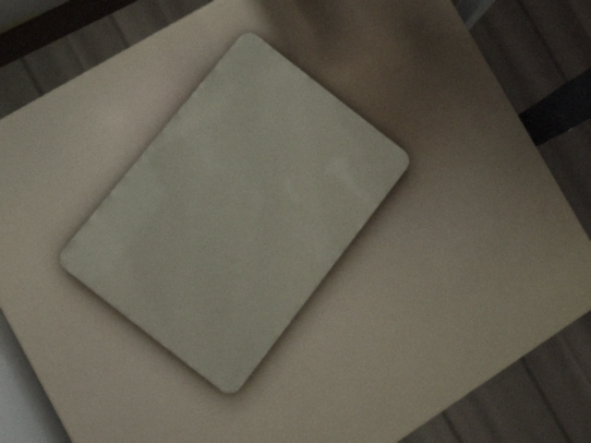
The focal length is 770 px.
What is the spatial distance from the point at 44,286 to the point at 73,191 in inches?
4.07

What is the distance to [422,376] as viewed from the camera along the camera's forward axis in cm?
82.5

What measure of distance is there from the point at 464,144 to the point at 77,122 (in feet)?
1.392

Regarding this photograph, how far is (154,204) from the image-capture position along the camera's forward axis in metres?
0.798

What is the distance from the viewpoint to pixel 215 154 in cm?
81.0

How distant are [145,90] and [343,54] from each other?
0.223m

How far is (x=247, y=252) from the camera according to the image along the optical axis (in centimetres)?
80.2

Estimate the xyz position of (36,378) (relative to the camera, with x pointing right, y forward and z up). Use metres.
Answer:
(-0.297, 0.881, -0.181)

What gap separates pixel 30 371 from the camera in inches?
34.32

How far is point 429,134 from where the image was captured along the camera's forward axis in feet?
2.811

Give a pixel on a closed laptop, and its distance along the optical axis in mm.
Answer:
(221, 245), 800 mm

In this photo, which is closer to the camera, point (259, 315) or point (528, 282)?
point (259, 315)

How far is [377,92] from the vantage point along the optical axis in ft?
2.810

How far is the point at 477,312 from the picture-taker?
839 mm

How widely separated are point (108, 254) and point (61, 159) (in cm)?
11.7

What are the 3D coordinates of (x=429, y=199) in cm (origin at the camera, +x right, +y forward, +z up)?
(14.8, 84.8, 2.4)

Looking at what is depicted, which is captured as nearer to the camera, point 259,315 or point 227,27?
point 259,315
